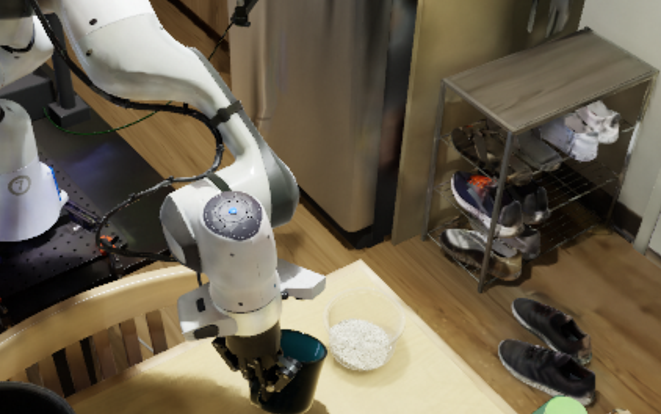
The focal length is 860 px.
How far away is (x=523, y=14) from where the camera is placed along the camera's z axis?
8.301ft

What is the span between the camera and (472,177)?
260.6 cm

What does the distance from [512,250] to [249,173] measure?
1.71 metres

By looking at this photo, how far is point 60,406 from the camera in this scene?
3.924ft

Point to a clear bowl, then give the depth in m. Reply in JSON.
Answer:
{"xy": [372, 308], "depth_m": 1.500}

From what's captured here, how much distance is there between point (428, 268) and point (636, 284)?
2.245 ft

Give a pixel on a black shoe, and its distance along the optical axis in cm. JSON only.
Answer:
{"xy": [541, 323], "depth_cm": 249.8}

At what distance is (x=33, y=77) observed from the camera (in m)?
1.90

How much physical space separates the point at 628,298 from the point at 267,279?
6.343 ft

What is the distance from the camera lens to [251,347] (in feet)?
3.69

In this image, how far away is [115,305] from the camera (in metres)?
1.43

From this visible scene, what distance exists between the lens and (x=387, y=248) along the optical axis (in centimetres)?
281.3

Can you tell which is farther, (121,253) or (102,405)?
(102,405)

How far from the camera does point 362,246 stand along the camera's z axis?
109.38 inches

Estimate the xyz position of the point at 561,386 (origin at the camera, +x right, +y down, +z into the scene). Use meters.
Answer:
(0.641, 0.498, 2.339)

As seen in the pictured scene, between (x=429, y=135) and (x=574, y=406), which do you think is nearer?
(x=574, y=406)

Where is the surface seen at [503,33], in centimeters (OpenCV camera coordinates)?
(51.9, -51.9, 252.4)

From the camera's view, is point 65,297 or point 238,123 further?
point 65,297

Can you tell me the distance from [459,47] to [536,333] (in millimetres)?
875
